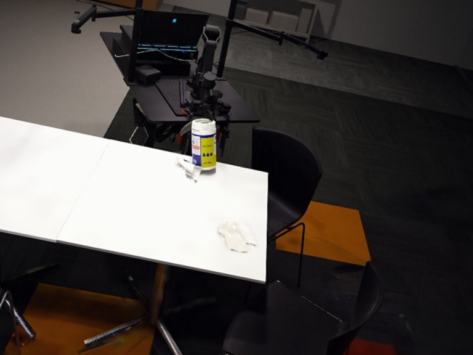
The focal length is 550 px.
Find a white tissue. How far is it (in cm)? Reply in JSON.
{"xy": [189, 165], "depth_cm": 244.5}
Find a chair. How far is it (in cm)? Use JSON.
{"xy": [295, 157], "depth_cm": 279.9}
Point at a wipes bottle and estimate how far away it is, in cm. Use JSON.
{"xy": [208, 158], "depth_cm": 243.7}
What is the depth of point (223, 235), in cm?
212.2
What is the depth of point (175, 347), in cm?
248.3
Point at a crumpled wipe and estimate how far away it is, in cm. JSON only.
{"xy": [239, 234], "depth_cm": 212.3}
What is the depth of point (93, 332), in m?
2.517
